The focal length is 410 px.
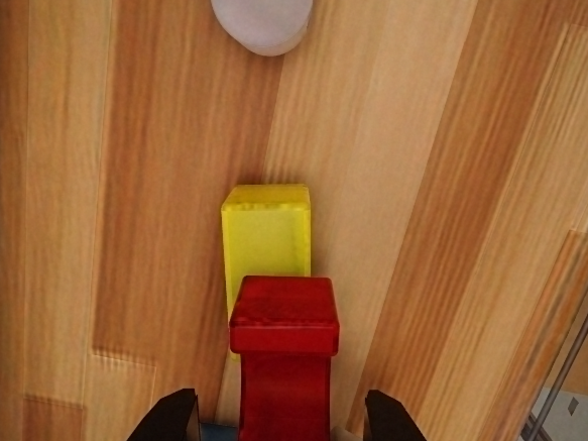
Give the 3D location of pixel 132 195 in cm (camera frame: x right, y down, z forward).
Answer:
(-6.3, -1.0, 15.8)

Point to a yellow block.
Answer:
(272,211)

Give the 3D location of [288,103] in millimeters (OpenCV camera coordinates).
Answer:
(-2, -42, 147)

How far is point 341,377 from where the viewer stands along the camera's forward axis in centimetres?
18.2

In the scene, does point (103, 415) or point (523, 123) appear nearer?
point (523, 123)

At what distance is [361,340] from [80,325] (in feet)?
0.40

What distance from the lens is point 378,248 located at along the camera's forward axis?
0.535 ft

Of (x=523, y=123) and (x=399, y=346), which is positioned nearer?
(x=523, y=123)

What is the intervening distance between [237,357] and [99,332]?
0.236 feet

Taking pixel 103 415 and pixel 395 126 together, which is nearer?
pixel 395 126

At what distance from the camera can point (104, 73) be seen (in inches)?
5.70

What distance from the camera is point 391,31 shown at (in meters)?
0.14

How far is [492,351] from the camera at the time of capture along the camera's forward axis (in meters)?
0.18

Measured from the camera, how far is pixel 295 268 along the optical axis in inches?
5.31

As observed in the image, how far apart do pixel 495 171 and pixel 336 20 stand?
8.0 cm

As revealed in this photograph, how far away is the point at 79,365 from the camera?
0.598 ft

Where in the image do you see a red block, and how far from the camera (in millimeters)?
[279, 417], 133 millimeters

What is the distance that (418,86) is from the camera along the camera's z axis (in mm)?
144

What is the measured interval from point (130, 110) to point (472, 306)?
0.16 metres
